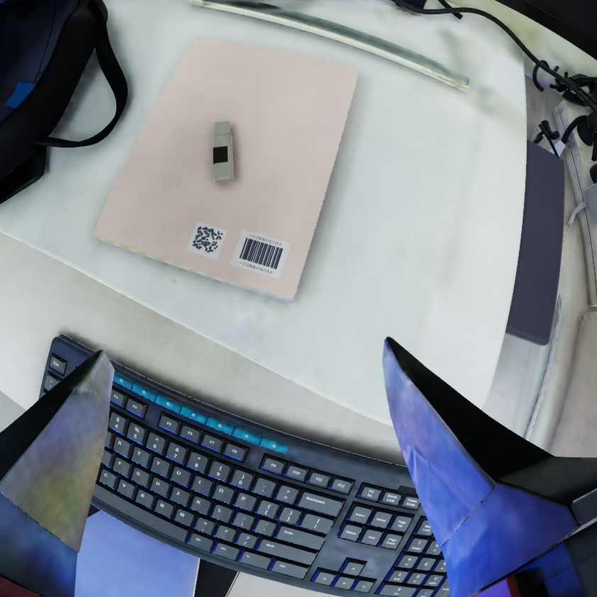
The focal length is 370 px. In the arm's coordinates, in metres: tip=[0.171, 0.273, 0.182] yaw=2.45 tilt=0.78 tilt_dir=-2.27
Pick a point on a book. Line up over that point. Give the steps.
Book: at (252, 243)
Going straight down, the gripper lands at: (263, 357)
Gap right in the picture: about -0.002 m
Gap up in the picture: about 0.078 m
Picture right, in the arm's axes = (cos(yaw), sin(yaw)) = (cos(2.45), sin(2.45)) = (-0.770, 0.638)
Picture up, in the arm's axes = (-sin(yaw), cos(yaw)) = (-0.638, -0.770)
Move = gap right * picture right + gap up * picture up = -0.002 * (-0.770, 0.638) + 0.078 * (-0.638, -0.770) = (-0.048, -0.061) m
Goal = tip + move = (0.171, 0.273) + (-0.048, -0.061) = (0.123, 0.212) m
Distance to move = sqrt((-0.048)^2 + (-0.061)^2) = 0.078 m
Lined up already (within 0.02 m)? 0.078 >= 0.02, so no
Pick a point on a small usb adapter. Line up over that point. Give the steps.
Small usb adapter: at (220, 157)
Going straight down, the gripper lands at: (263, 357)
Gap right in the picture: about -0.023 m
Gap up in the picture: about 0.143 m
Picture right, in the arm's axes = (cos(yaw), sin(yaw)) = (cos(2.45), sin(2.45)) = (-0.770, 0.638)
Picture up, in the arm's axes = (-sin(yaw), cos(yaw)) = (-0.638, -0.770)
Move = gap right * picture right + gap up * picture up = -0.023 * (-0.770, 0.638) + 0.143 * (-0.638, -0.770) = (-0.074, -0.125) m
Goal = tip + move = (0.171, 0.273) + (-0.074, -0.125) = (0.097, 0.148) m
Distance to move = sqrt((-0.074)^2 + (-0.125)^2) = 0.145 m
Lined up already (within 0.02 m)? 0.145 >= 0.02, so no
